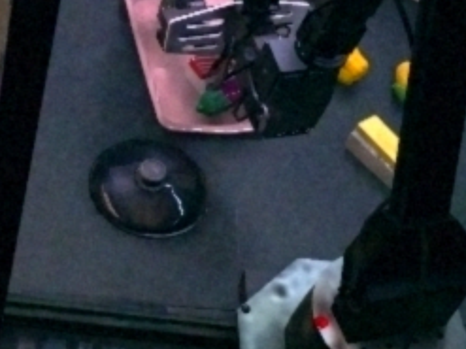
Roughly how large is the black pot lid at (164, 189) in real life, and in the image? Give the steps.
Real span ≈ 11.8 cm
Edge pixels: (88, 189), (208, 189)
Apparent span = 208 − 88 = 120 px
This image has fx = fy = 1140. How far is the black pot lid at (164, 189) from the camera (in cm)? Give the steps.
Depth = focal length × real span ÷ apparent span = 1140 × 11.8 ÷ 120 = 112.1 cm
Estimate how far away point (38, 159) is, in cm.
111.0
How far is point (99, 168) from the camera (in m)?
1.101
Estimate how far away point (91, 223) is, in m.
1.068
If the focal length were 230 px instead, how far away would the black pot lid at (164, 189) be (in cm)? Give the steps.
Depth = focal length × real span ÷ apparent span = 230 × 11.8 ÷ 120 = 22.6 cm
